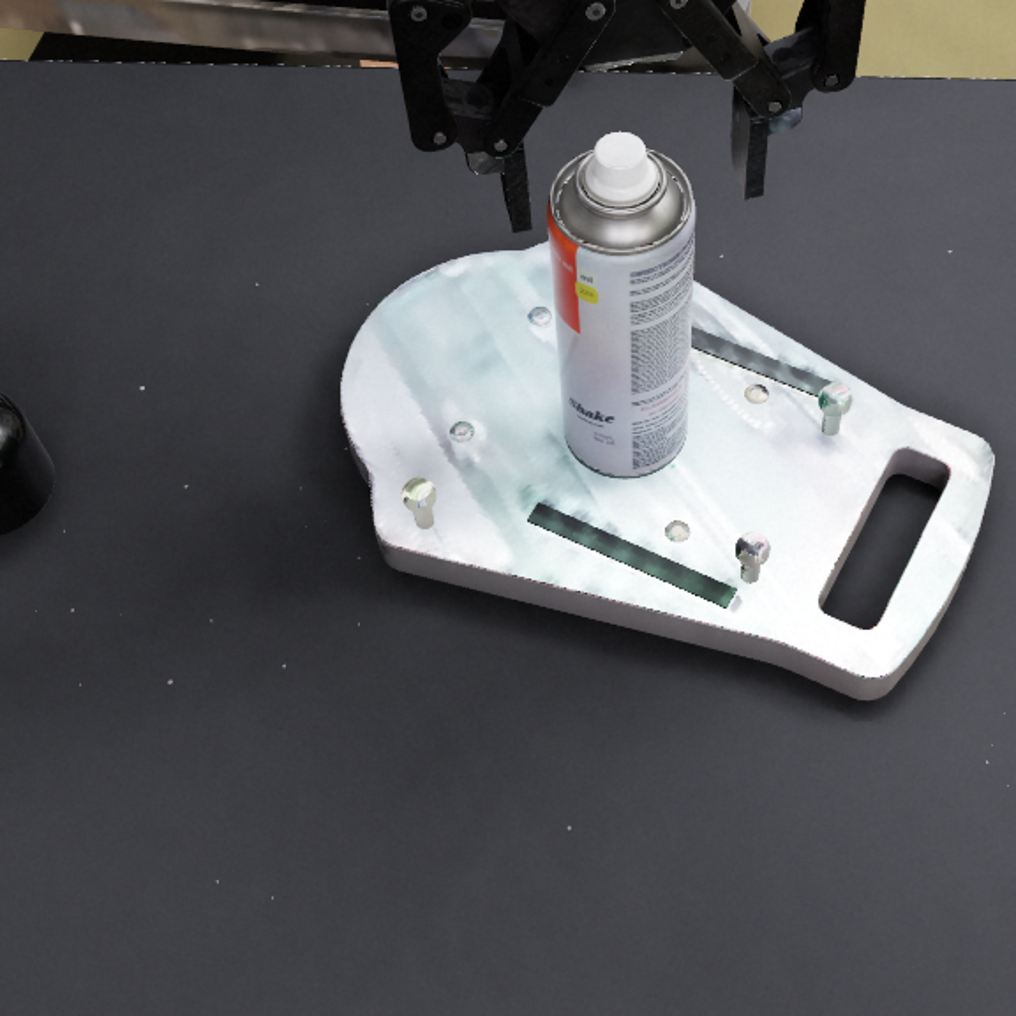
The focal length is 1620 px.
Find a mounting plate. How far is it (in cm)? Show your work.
Pixel: (487, 438)
Edges: (344, 369), (973, 545)
Apparent size = √((973 − 344)² + (545 − 369)²) = 653 px
Actual size ≈ 27.8 cm
Depth = focal length × actual size ÷ apparent size = 1620 × 27.8 ÷ 653 = 69.0 cm
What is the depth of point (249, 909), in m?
0.600
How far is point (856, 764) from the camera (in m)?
0.627
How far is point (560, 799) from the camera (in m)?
0.621
